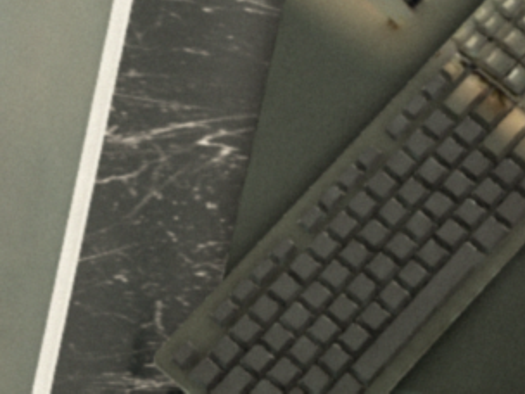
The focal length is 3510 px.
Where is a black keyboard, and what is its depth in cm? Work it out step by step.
Location: (422, 182)
Opposite edges: (371, 123), (512, 255)
Size in the image = √((512 - 371)² + (255 - 123)²) = 193 px
Physical size ≈ 13.1 cm
Distance = focal length · physical size / size in the image = 3510 · 13.1 / 193 = 238.2 cm
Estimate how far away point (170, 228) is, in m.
2.37
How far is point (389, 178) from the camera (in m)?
2.32
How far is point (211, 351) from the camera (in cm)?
228.0
